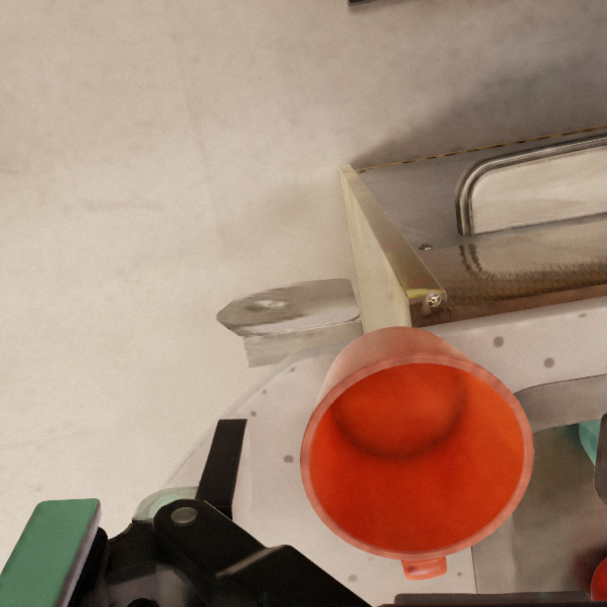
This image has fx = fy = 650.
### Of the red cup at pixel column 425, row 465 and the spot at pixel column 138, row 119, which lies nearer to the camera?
The red cup at pixel column 425, row 465

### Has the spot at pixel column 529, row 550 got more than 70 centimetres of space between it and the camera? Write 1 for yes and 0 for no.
0

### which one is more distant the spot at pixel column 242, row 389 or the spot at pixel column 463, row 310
The spot at pixel column 242, row 389

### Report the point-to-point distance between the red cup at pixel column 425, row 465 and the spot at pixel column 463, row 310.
5.0 centimetres

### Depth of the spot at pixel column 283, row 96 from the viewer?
71.3 centimetres

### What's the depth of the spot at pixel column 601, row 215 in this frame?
31.4 centimetres

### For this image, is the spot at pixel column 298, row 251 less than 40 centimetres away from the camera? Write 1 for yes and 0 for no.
0

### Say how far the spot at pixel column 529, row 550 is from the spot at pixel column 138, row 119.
60.0 centimetres

